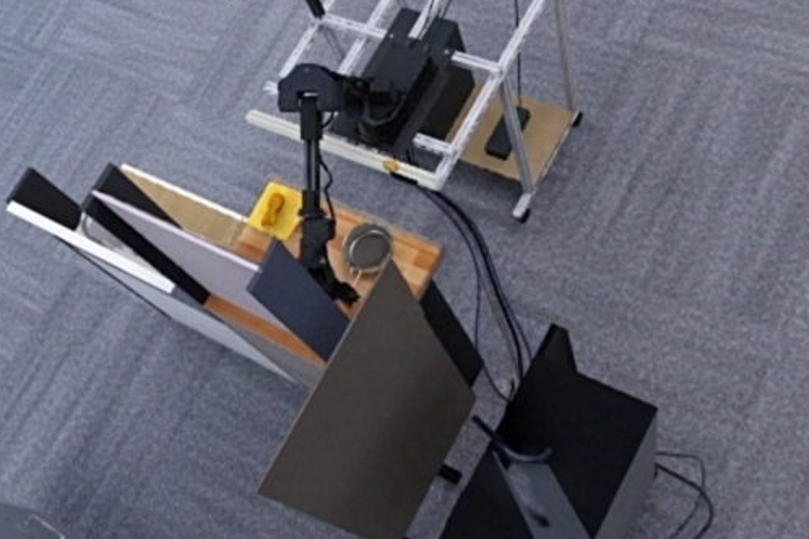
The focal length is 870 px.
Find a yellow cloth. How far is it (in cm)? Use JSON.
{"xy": [283, 228], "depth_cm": 171.4}
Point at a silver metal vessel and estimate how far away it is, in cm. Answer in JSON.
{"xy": [367, 257], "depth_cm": 163.9}
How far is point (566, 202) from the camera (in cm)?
221.8
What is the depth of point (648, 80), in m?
2.272
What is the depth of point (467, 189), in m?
2.316
